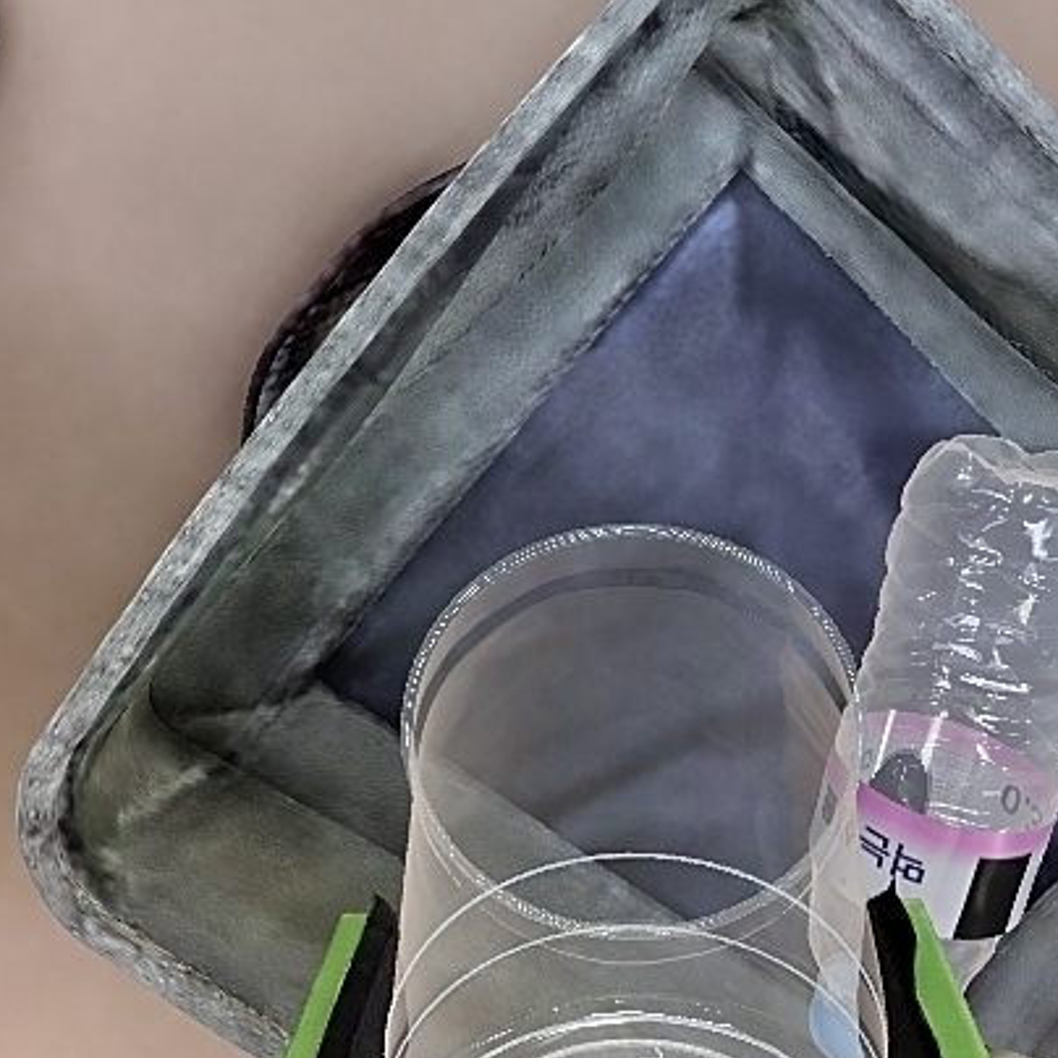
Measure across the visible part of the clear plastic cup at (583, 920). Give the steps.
Actual size ~ 6.0 cm
Opposite edges: (401, 920), (869, 920)
Apparent size = 869 - 401 = 468 px
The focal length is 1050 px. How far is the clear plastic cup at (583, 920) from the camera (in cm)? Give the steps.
Depth = focal length * actual size / apparent size = 1050 * 6.0 / 468 = 13.5 cm
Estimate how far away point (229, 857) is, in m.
0.219
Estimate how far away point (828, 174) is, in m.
0.239
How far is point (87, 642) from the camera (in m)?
0.257
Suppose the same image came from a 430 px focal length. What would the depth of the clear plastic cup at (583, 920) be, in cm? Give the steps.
Depth = focal length * actual size / apparent size = 430 * 6.0 / 468 = 5.5 cm
